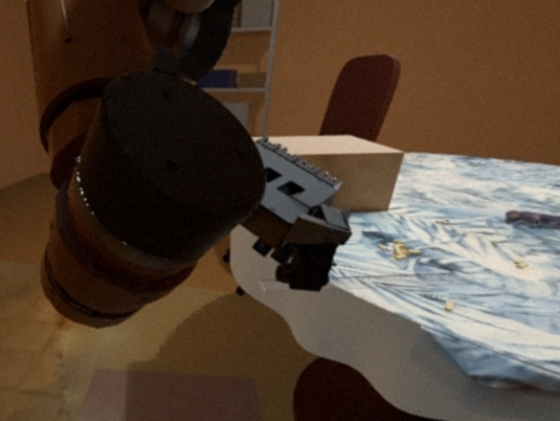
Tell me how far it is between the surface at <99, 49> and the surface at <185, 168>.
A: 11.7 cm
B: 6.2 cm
A

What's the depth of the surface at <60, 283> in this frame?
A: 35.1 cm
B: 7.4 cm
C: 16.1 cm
C

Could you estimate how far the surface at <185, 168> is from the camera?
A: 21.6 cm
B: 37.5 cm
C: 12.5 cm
C

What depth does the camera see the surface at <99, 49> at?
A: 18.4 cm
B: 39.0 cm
A

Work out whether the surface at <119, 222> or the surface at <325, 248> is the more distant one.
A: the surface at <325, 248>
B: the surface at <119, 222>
A

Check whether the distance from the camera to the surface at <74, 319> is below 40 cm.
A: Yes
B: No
A

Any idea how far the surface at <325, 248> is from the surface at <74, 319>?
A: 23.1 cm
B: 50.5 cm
A

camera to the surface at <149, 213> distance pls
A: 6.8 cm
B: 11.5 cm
B

